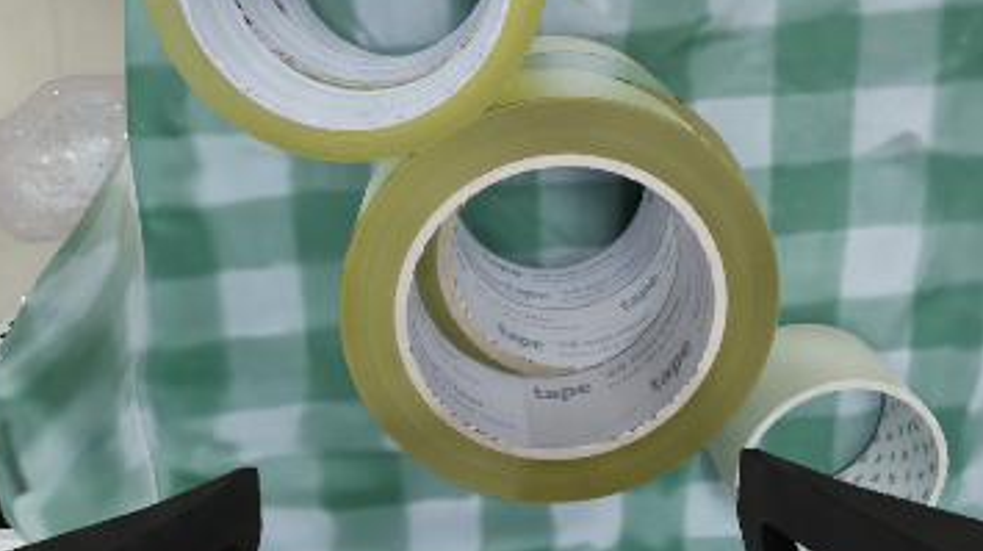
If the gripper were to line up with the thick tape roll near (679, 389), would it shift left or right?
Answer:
right
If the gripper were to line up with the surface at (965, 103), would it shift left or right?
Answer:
right
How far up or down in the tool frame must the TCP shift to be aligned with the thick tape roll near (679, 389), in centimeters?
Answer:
1.5 cm down
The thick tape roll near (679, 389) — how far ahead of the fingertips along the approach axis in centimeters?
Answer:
7.0 cm
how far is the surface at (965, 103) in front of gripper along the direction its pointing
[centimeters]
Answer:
19.6 cm
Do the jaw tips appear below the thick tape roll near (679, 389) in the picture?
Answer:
yes
